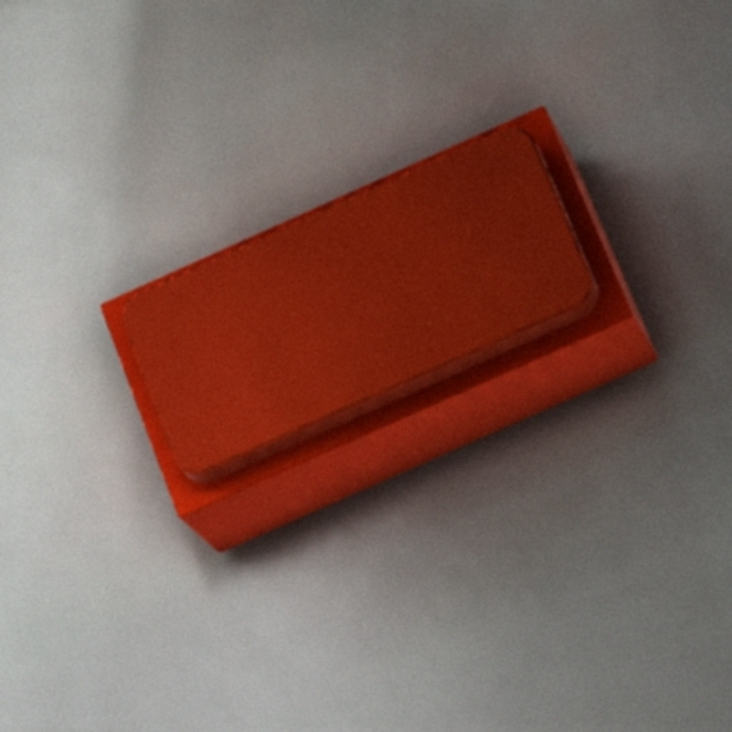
The breadth of the red building block toy at (278, 426) is about 1.5 inches.
In real life, the red building block toy at (278, 426) is about 2.6 inches long.
